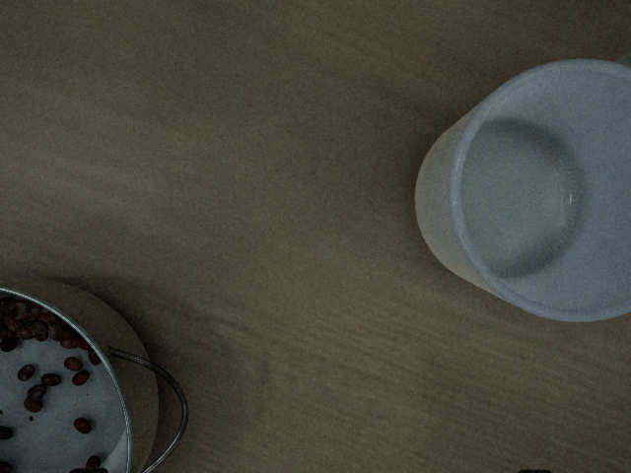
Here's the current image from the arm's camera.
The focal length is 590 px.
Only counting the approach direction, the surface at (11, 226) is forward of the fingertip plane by 142mm.
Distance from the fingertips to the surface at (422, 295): 142mm.
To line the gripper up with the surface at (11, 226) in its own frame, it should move 138mm to the left and 18mm down.
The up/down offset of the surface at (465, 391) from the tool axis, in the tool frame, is 83mm down.
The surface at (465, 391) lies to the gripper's right.
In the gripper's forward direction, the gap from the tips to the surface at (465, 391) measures 105mm.
